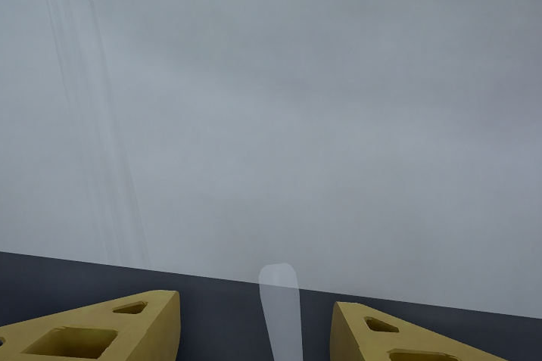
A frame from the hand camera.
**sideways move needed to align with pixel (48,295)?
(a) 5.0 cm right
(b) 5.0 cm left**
(b)

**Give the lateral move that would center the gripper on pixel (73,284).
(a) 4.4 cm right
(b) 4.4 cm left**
(b)

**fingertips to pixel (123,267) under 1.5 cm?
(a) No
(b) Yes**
(a)

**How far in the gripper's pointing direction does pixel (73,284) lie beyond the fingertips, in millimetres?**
10 mm

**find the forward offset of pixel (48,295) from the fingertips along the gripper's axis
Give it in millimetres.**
8 mm

